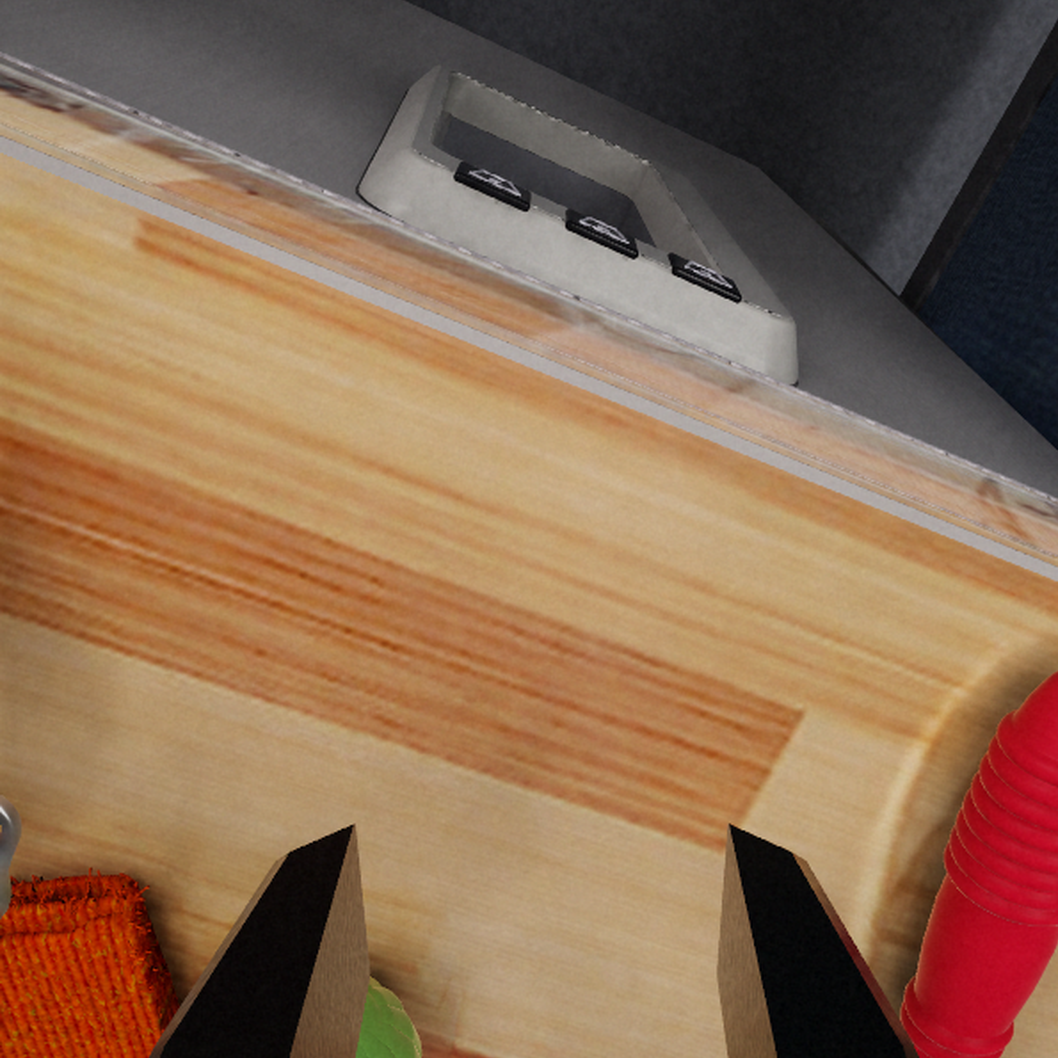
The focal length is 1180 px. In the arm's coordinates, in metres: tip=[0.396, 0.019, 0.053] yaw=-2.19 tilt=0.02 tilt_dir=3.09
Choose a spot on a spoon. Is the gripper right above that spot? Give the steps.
Spoon: pixel (1046, 850)
Spot straight below the gripper: (545, 685)
Error right in the image ≈ 0.077 m
Error up in the image ≈ -0.016 m
Image right, in the arm's axes = (cos(yaw), sin(yaw)) = (cos(-2.19), sin(-2.19)) = (-0.580, -0.814)
Image up, in the arm's axes = (-sin(yaw), cos(yaw)) = (0.814, -0.580)
Move = error right * image right + error up * image up = 0.077 * (-0.580, -0.814) + (-0.016) * (0.814, -0.580) = (-0.058, -0.053) m
Target = tip + move = (0.396, 0.019) + (-0.058, -0.053) = (0.338, -0.034) m
Distance to move = sqrt((-0.058)^2 + (-0.053)^2) = 0.079 m
Lined up (within 0.02 m)? 0.079 >= 0.02, so no
